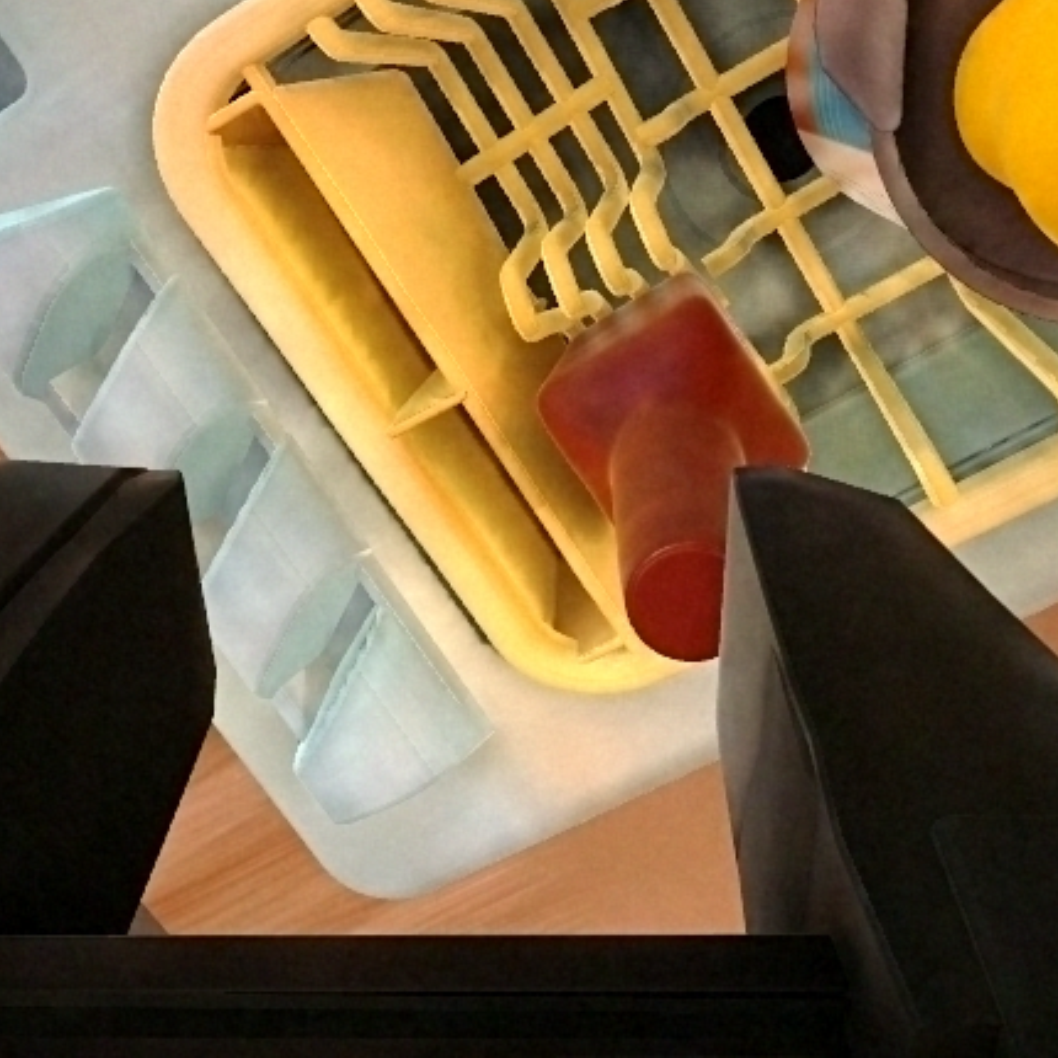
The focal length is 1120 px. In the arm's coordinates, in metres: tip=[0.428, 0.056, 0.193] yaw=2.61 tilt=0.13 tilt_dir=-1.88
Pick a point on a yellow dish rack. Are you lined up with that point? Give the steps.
Yellow dish rack: pixel (429, 330)
Spot straight below the gripper: (564, 250)
Error right in the picture ≈ -0.019 m
Error up in the picture ≈ -0.003 m
Picture right, in the arm's axes = (cos(yaw), sin(yaw)) = (cos(2.61), sin(2.61)) = (-0.862, 0.507)
Picture up, in the arm's axes = (-sin(yaw), cos(yaw)) = (-0.507, -0.862)
Move = error right × picture right + error up × picture up = -0.019 × (-0.862, 0.507) + (-0.003) × (-0.507, -0.862) = (0.018, -0.007) m
Goal = tip + move = (0.428, 0.056) + (0.018, -0.007) = (0.446, 0.049) m
Length of the move = √(0.018² + (-0.007)²) = 0.019 m
Lined up (within 0.02 m)? 0.019 < 0.02, so yes
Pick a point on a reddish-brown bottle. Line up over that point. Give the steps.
Reddish-brown bottle: pixel (638, 389)
Spot straight below the gripper: (564, 250)
Error right in the picture ≈ 0.015 m
Error up in the picture ≈ -0.008 m
Picture right, in the arm's axes = (cos(yaw), sin(yaw)) = (cos(2.61), sin(2.61)) = (-0.862, 0.507)
Picture up, in the arm's axes = (-sin(yaw), cos(yaw)) = (-0.507, -0.862)
Move = error right × picture right + error up × picture up = 0.015 × (-0.862, 0.507) + (-0.008) × (-0.507, -0.862) = (-0.009, 0.015) m
Goal = tip + move = (0.428, 0.056) + (-0.009, 0.015) = (0.419, 0.071) m
Length of the move = √((-0.009)² + 0.015²) = 0.017 m
Lined up before the move (within 0.02 m)? 0.017 < 0.02, so yes
